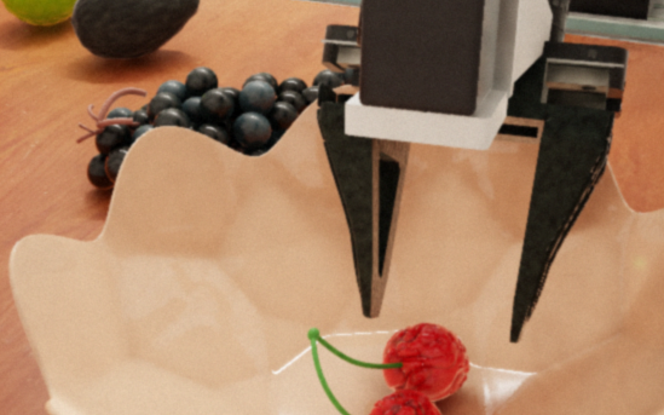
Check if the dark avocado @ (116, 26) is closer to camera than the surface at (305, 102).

no

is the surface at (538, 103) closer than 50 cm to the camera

yes

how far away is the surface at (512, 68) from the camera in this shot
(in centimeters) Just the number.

26.2

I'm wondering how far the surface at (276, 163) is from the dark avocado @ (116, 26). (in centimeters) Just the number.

27.0

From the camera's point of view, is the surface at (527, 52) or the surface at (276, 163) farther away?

surface at (276, 163)

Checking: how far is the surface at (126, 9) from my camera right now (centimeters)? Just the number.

63.3

